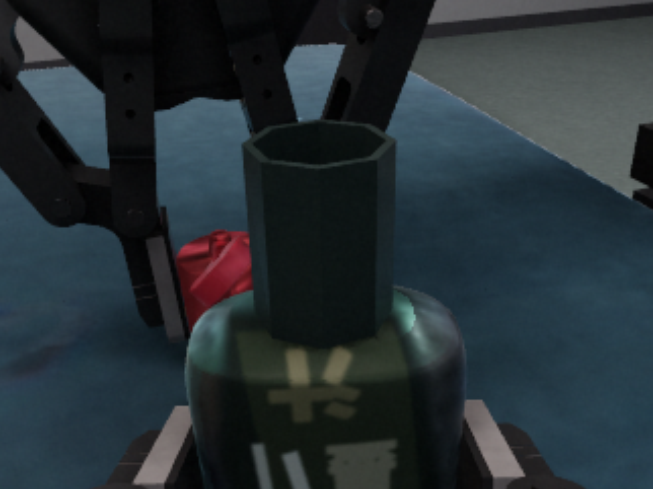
Input: What distance is the spot at column 272, row 31 from the camera at?
Output: Roughly 191 millimeters.
Input: Is it the dark ink bottle at column 337, row 425 or the spot at column 120, row 364 that's farther from the camera?
Output: The spot at column 120, row 364 is further.
Input: How far from the camera would you say the spot at column 441, row 309 is?
Output: I'd estimate 135 millimeters.
Input: How far is the spot at column 313, row 203 from me, looking through this camera?
Output: Roughly 110 millimeters from the viewpoint.
Input: Next: the spot at column 353, row 366 or the spot at column 489, row 248, which is closer to the camera?
Output: The spot at column 353, row 366 is the nearer one.
